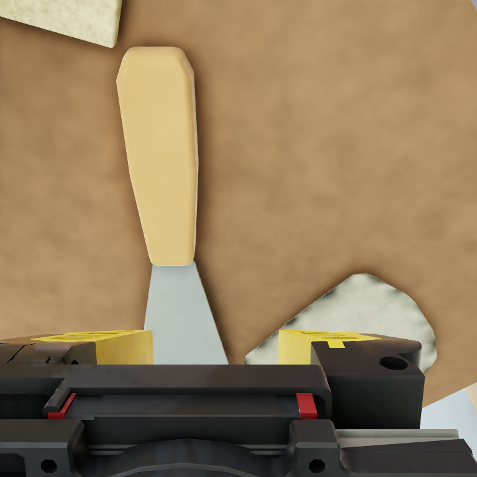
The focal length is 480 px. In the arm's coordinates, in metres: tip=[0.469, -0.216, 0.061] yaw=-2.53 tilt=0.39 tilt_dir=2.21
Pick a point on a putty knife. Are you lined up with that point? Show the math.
Putty knife: at (170, 81)
Where the gripper would land: (219, 225)
Error right in the image ≈ -0.016 m
Error up in the image ≈ 0.076 m
Image right, in the arm's axes = (cos(yaw), sin(yaw)) = (cos(-2.53), sin(-2.53)) = (-0.819, -0.574)
Image up, in the arm's axes = (-sin(yaw), cos(yaw)) = (0.574, -0.819)
Move = error right × image right + error up × image up = -0.016 × (-0.819, -0.574) + 0.076 × (0.574, -0.819) = (0.057, -0.053) m
New position = tip + move = (0.469, -0.216) + (0.057, -0.053) = (0.526, -0.269) m
Length of the move = √(0.057² + (-0.053)²) = 0.078 m
Lined up (within 0.02 m)? 0.078 ≥ 0.02, so no
